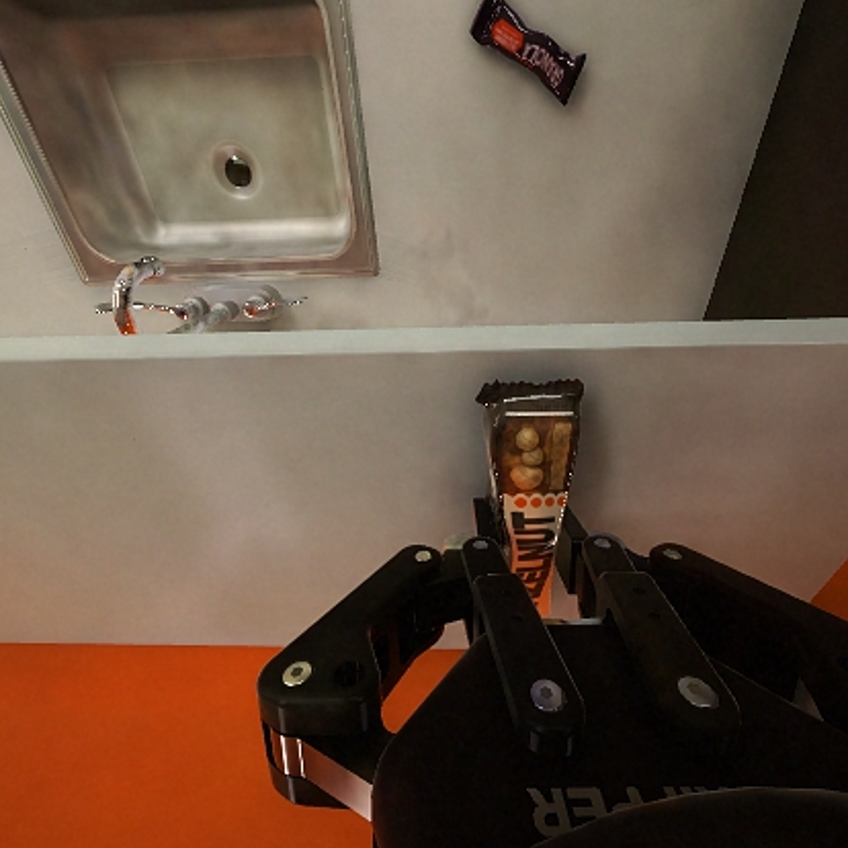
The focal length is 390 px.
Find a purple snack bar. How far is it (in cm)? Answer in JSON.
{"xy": [535, 48], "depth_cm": 45.3}
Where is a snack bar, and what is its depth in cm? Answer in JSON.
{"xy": [519, 474], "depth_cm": 13.1}
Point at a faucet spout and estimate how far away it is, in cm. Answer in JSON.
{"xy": [130, 275], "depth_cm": 40.8}
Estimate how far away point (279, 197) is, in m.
0.659
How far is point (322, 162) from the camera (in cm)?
63.1
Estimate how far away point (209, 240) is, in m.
0.684
